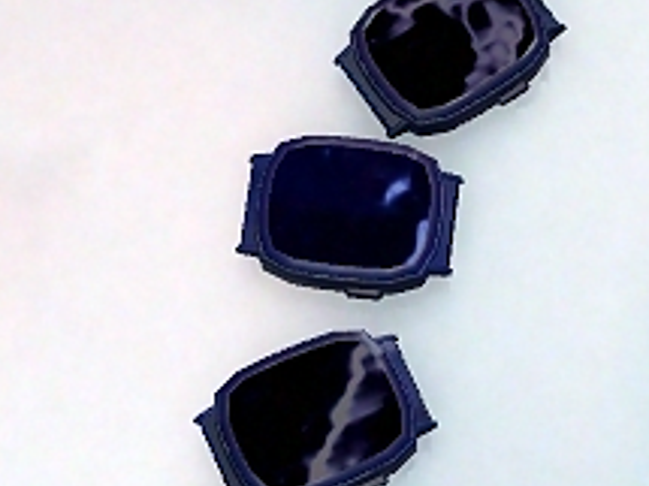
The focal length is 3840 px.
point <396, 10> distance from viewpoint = 104.6 cm
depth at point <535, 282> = 103.2 cm
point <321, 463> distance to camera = 100.1 cm
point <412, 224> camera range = 102.4 cm
